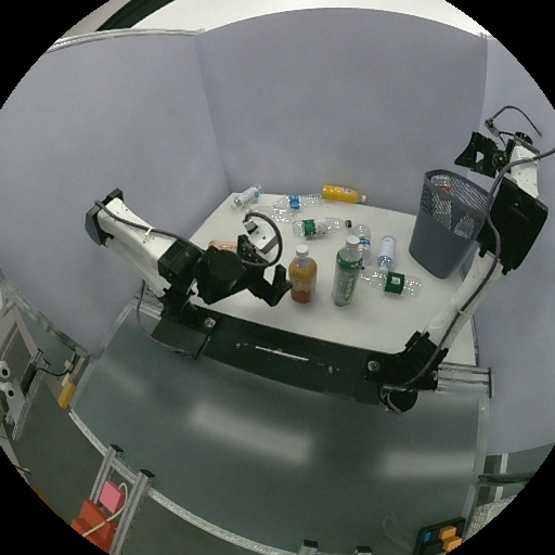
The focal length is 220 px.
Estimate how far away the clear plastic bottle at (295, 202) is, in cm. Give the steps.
Real size ≈ 20.8 cm
Edges: (274, 204), (321, 200)
Apparent size = √((321 - 274)² + (204 - 200)²) = 47 px
Depth = focal length × real size / apparent size = 220 × 20.8 / 47 = 97.4 cm
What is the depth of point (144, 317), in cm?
64.9
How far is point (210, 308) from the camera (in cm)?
65.4
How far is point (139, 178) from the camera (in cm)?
63.2
